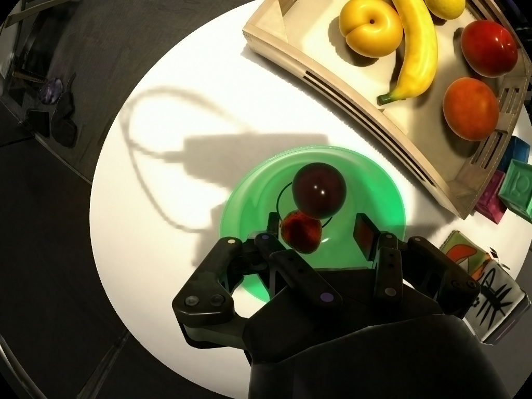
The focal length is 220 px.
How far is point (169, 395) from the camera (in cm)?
45.9
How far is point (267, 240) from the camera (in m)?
0.117
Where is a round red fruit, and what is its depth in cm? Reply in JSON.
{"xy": [472, 64], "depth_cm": 14.1}
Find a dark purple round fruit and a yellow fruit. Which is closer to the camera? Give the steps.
Dark purple round fruit: pixel (320, 187), depth: about 17.3 cm
Yellow fruit: pixel (384, 34), depth: about 12.3 cm
Compare the depths: 12.3 < 17.3
Answer: yellow fruit
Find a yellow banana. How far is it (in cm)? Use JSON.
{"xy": [416, 78], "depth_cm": 15.0}
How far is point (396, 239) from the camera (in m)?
0.112
